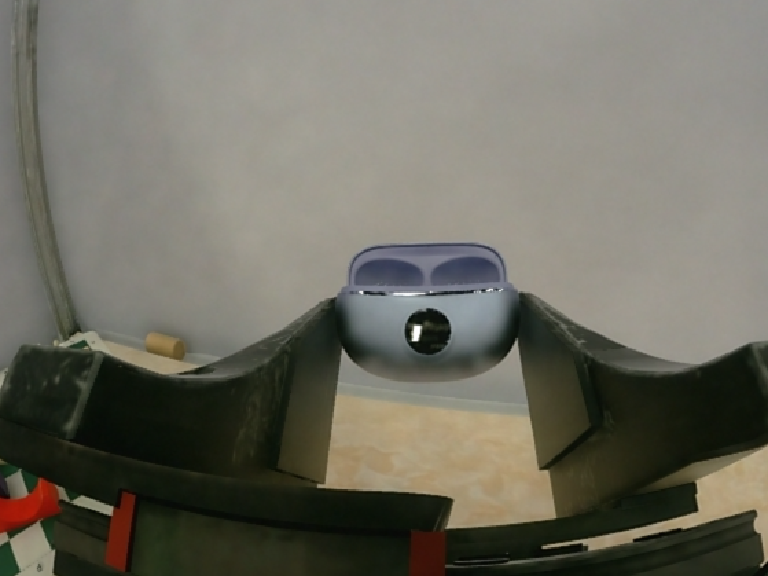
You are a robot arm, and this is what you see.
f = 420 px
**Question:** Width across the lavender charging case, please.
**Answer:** The lavender charging case has a width of 0.061 meters.

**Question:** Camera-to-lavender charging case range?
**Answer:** The depth of the lavender charging case is 0.132 meters.

